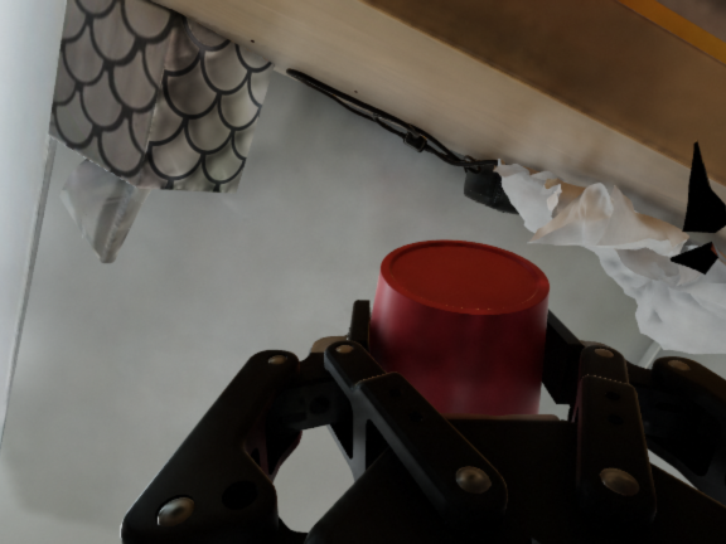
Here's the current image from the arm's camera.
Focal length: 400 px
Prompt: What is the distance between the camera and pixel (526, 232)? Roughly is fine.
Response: 25 inches

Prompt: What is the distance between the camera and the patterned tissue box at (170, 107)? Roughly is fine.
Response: 12 inches

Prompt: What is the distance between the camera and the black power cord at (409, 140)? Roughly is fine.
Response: 16 inches

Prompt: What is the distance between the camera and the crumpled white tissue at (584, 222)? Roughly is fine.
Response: 6 inches

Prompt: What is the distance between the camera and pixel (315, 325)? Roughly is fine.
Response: 26 inches

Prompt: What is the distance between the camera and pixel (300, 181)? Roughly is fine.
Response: 23 inches

